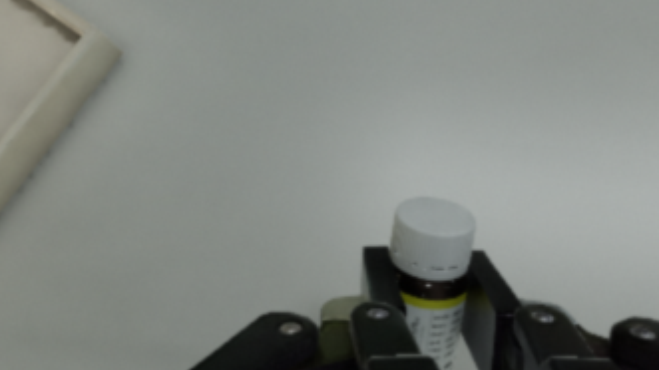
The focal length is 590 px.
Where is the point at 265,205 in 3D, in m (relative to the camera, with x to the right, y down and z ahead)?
(-0.032, 0.009, 0.293)

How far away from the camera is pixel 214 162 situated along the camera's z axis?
30.4 centimetres

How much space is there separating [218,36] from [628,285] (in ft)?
0.778

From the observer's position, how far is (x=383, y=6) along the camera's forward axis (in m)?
0.305

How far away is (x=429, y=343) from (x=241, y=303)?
0.144 metres

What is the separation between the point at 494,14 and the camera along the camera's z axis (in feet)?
0.955

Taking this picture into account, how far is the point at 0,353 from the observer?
11.98 inches

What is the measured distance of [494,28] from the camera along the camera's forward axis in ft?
0.949

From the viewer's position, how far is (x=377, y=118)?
0.291 m

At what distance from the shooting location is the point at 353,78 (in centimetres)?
29.9

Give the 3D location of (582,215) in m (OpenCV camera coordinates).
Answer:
(0.113, 0.013, 0.262)

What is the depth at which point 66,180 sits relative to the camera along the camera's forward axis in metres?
0.320

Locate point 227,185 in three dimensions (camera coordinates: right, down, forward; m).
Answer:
(-0.052, -0.001, 0.300)

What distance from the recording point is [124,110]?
0.322 meters
